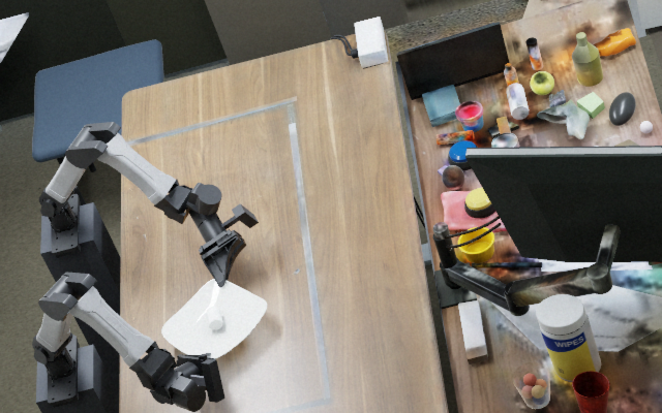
Q: How far back from the lens is the black rectangular panel at (485, 50)?
[a] 9.0 feet
[b] 28.6 feet
[c] 16.1 feet
[d] 51.1 feet
A: [c]
Q: The point at (552, 340) is how far from the white wipes canister at (566, 340)? I need it in feet.
A: 0.1 feet
Q: What distance is there between the red cup at (589, 382) and the white square plate at (206, 340)?
[a] 5.0 feet
[b] 3.0 feet
A: [b]
